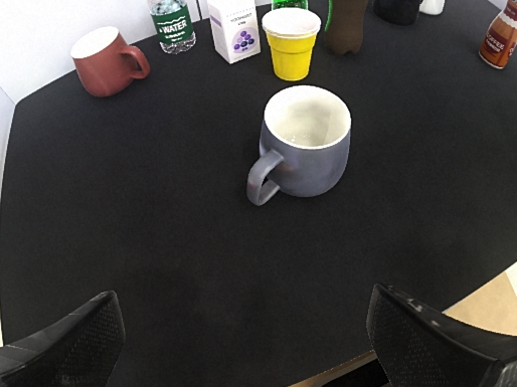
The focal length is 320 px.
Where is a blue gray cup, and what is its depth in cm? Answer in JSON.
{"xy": [315, 150], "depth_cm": 25.5}
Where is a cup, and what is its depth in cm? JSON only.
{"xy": [281, 26], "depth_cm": 37.4}
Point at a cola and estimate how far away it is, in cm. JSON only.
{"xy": [344, 29], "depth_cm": 37.7}
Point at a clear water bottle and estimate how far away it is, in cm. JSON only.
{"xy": [167, 24], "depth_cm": 40.4}
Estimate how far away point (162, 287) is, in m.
0.310
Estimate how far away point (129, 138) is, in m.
0.396
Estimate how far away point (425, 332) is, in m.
0.077
